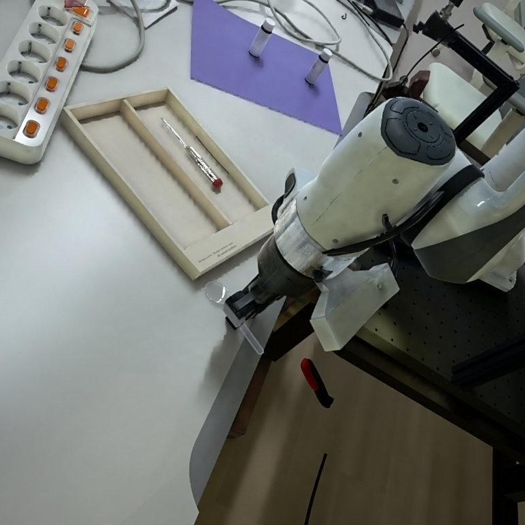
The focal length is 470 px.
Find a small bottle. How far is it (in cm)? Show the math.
Pixel: (322, 60)
Edges: (307, 82), (329, 50)
Apparent span = sqrt((329 - 307)^2 + (82 - 50)^2) = 39 px
Real span ≈ 8.0 cm
Distance = focal length * real span / apparent span = 470 * 8.0 / 39 = 96.4 cm
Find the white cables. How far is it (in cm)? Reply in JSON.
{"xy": [311, 42], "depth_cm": 108.6}
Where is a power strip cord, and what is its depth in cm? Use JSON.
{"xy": [98, 69], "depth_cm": 70.1}
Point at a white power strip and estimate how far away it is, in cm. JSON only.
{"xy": [22, 93], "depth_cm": 58.4}
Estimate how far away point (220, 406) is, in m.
0.543
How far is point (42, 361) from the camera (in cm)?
46.8
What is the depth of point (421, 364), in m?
0.705
